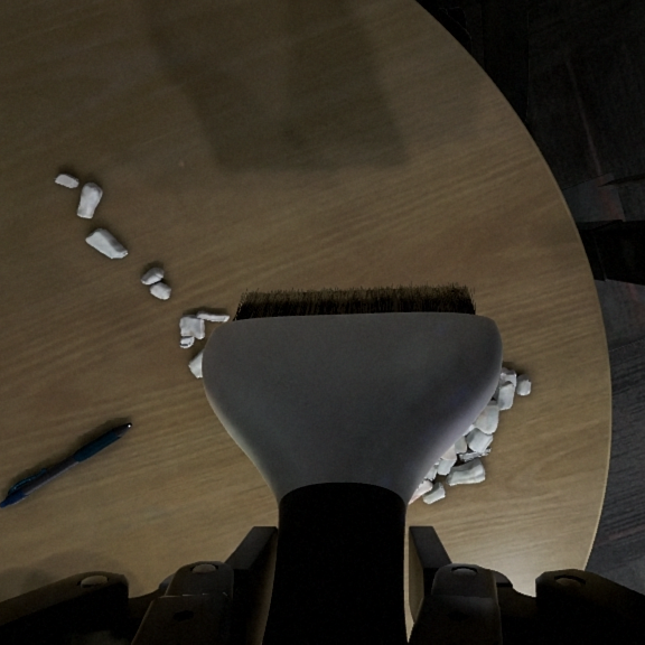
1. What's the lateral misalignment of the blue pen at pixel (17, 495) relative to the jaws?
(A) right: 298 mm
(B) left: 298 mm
(B)
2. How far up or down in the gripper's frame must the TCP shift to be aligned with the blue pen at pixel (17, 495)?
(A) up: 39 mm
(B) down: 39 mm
(B)
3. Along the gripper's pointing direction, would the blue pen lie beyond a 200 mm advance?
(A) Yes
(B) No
(A)
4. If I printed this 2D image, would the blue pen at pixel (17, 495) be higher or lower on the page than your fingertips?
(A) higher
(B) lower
(A)
